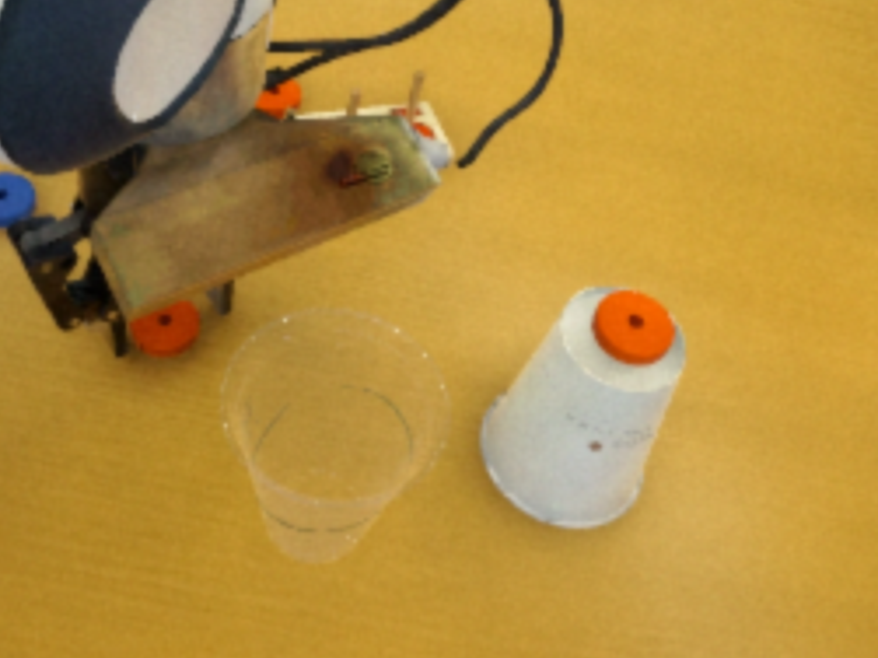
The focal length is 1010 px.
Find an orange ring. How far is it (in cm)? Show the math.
Pixel: (620, 323)
Edge pixels: (602, 298), (660, 356)
Span in the image = √((660 - 602)² + (356 - 298)²) = 82 px
True span ≈ 3.7 cm
Depth = focal length · true span / span in the image = 1010 · 3.7 / 82 = 45.6 cm
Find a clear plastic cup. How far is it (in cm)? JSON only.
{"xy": [327, 456], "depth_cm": 51.1}
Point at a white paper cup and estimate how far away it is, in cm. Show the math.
Pixel: (606, 414)
Edge pixels: (525, 364), (650, 451)
Span in the image = √((650 - 525)² + (451 - 364)²) = 152 px
True span ≈ 7.3 cm
Depth = focal length · true span / span in the image = 1010 · 7.3 / 152 = 48.5 cm
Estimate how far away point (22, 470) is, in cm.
49.3
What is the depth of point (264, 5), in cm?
37.8
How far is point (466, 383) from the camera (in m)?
0.57
